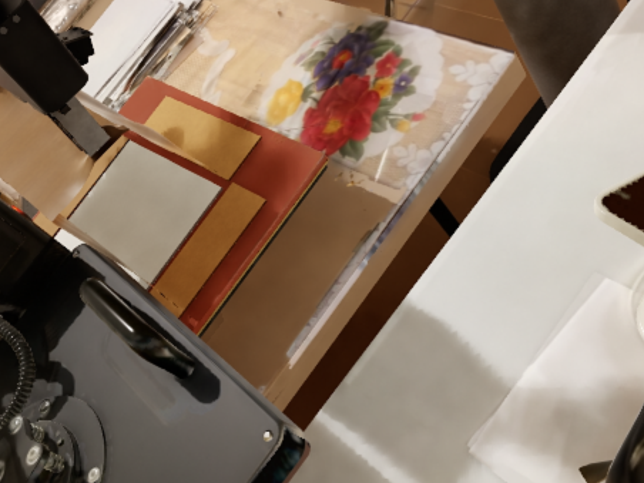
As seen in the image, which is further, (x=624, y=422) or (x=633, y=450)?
(x=624, y=422)

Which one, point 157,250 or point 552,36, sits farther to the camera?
point 552,36

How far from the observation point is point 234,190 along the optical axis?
0.909 metres

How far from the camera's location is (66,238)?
103.1 centimetres

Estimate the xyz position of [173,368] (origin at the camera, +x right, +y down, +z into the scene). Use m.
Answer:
(-0.127, 0.108, 0.689)

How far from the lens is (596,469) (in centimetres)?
49.1

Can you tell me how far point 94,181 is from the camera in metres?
1.063

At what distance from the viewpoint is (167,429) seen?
686mm

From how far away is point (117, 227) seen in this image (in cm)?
98.7

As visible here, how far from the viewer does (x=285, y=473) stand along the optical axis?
63.6 cm

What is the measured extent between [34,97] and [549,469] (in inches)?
20.54

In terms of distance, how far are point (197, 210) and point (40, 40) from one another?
384 millimetres

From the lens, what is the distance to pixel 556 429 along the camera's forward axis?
72.2 centimetres

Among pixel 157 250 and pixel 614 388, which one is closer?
pixel 614 388

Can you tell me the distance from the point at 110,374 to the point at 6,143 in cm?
25.5

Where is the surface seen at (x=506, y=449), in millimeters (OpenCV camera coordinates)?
(168, 189, 736)

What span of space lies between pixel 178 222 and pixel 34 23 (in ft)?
1.314
